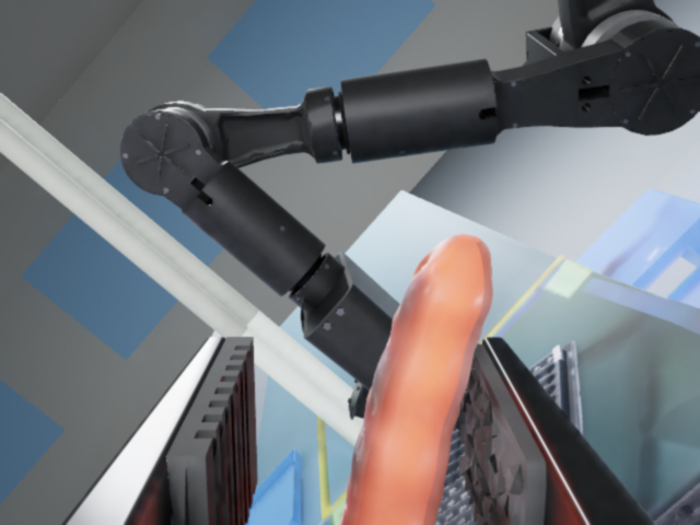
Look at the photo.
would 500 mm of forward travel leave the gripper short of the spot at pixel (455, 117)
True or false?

False.

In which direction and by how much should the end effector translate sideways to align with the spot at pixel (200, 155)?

99 mm left.

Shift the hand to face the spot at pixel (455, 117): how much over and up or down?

70 mm right, 33 mm up.

